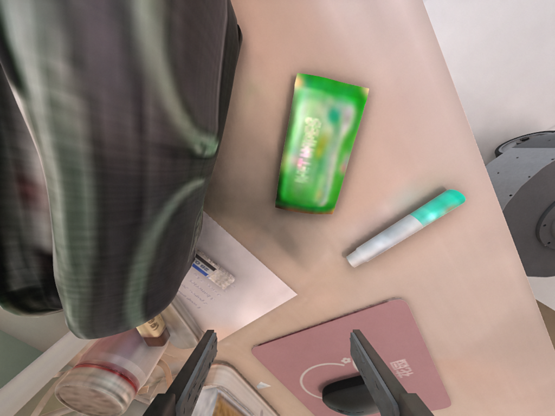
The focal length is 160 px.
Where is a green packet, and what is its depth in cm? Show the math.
Location: (324, 140)
Endpoints: (285, 139), (350, 153)
Size in the image = √((350 - 285)² + (153 - 139)²) = 66 px
Physical size ≈ 5.0 cm
Depth = focal length · physical size / size in the image = 160 · 5.0 / 66 = 12.1 cm
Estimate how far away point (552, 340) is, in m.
0.618
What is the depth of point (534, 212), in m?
0.551
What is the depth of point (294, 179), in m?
0.122
